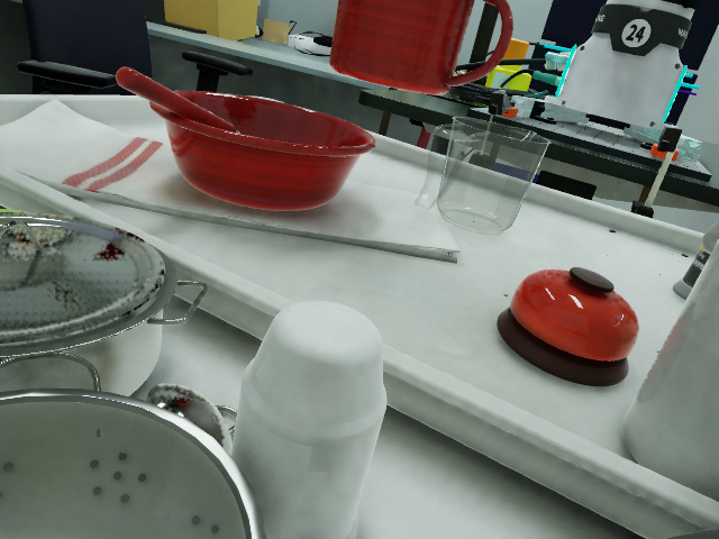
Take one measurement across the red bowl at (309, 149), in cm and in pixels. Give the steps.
Physical span ≈ 12.7 cm
Opposite edges: (167, 135), (351, 172)
Span in pixels = sqrt((351 - 167)^2 + (172 - 135)^2) = 188 px
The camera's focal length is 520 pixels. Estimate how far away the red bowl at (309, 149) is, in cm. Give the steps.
Depth = focal length * physical span / span in pixels = 520 * 12.7 / 188 = 35.1 cm
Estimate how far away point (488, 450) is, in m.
0.195
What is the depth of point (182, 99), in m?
0.319
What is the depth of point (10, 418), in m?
0.126
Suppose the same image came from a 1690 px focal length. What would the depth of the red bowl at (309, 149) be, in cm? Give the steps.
Depth = focal length * physical span / span in pixels = 1690 * 12.7 / 188 = 114.2 cm
